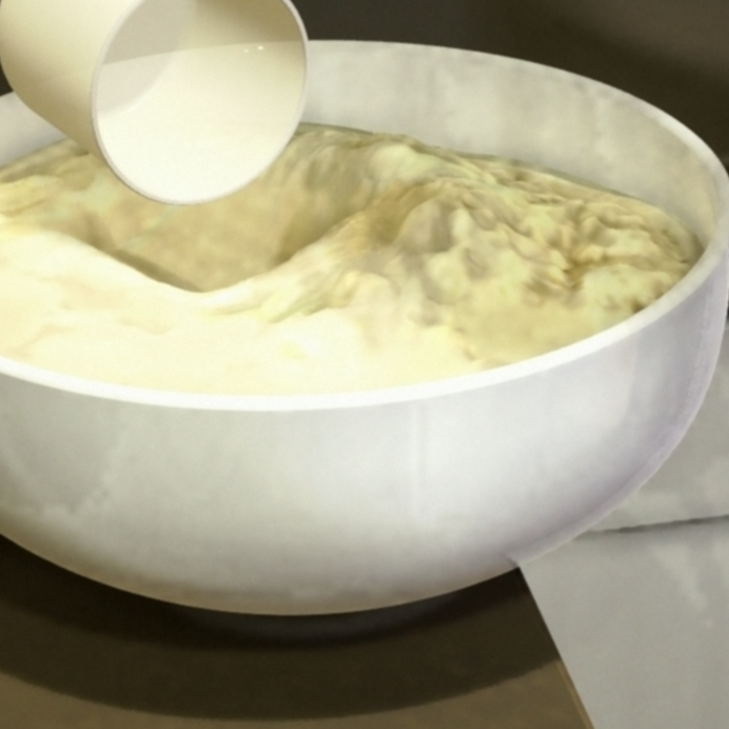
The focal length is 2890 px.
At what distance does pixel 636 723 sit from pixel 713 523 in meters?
0.065

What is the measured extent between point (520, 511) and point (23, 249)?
0.121 metres

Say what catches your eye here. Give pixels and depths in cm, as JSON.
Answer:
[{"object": "white bowl", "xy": [151, 492], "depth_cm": 47.8}, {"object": "scoop", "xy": [193, 116], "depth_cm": 58.4}]

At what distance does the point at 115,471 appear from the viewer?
47.8 centimetres

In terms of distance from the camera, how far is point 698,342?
20.06 inches

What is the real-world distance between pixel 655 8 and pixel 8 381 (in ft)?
1.256

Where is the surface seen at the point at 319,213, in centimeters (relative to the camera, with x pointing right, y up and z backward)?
(-0.9, 3.0, -56.9)

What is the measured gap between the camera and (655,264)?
54.2 centimetres

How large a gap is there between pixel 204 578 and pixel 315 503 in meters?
0.027

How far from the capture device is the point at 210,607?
0.507m

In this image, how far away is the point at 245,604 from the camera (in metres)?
0.498

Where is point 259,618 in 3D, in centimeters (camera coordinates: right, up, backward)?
(-2.0, -4.7, -53.8)

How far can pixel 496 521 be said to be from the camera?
48.8cm

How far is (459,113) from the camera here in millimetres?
607

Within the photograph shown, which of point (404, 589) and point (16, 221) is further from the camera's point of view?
point (16, 221)

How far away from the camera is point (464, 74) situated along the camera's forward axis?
1.977 ft

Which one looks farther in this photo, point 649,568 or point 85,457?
point 649,568
